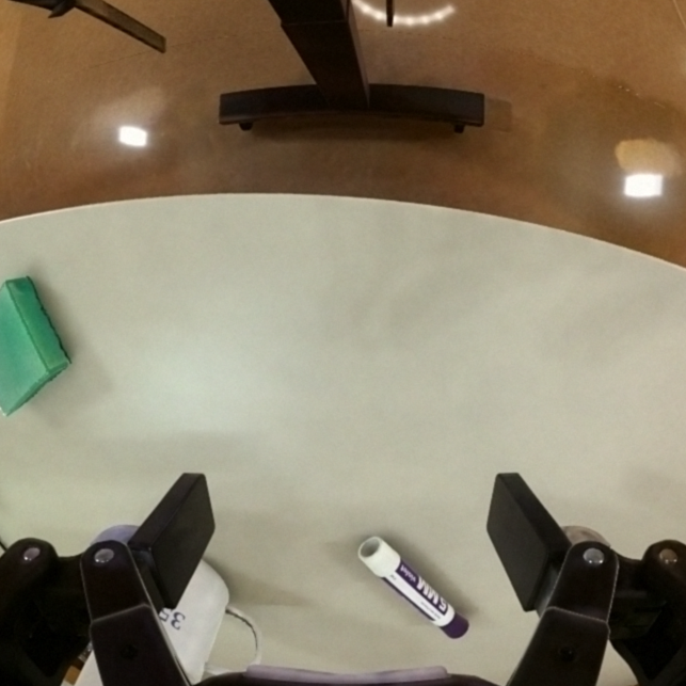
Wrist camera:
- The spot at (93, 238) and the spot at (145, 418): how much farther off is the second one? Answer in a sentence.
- Seen from the camera, the spot at (145, 418) lies further off than the spot at (93, 238) by about 30 mm.
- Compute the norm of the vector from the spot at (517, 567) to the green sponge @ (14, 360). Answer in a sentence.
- Measured point to point, the spot at (517, 567) and the green sponge @ (14, 360) are 257 mm apart.
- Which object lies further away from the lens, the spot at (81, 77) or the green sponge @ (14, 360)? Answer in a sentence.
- Of the spot at (81, 77) and the green sponge @ (14, 360), the one with the larger depth is the spot at (81, 77).
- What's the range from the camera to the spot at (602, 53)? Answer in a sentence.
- The camera is separated from the spot at (602, 53) by 615 mm.
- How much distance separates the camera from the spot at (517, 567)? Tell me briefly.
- The depth of the spot at (517, 567) is 75 mm.
